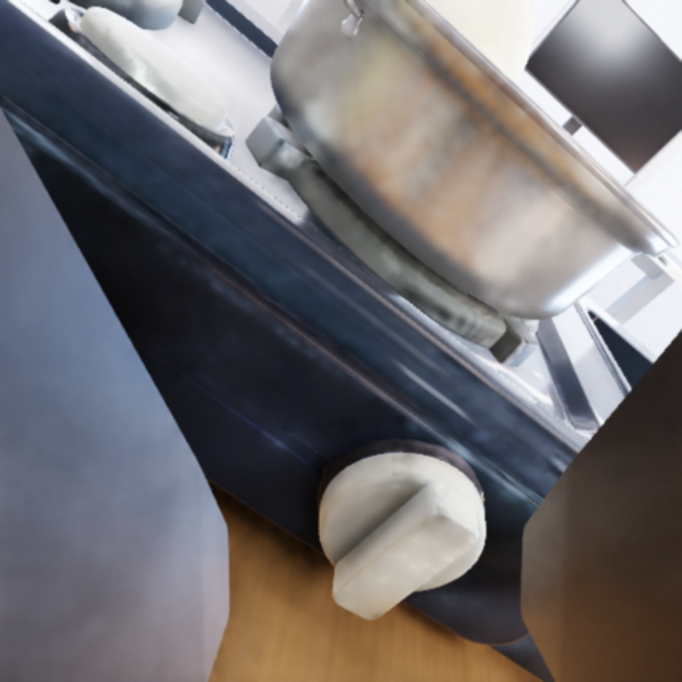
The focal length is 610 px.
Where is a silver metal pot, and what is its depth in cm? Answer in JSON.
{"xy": [466, 133], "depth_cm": 9.7}
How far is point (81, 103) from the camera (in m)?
0.084
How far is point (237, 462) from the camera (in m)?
0.102
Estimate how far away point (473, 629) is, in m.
0.117
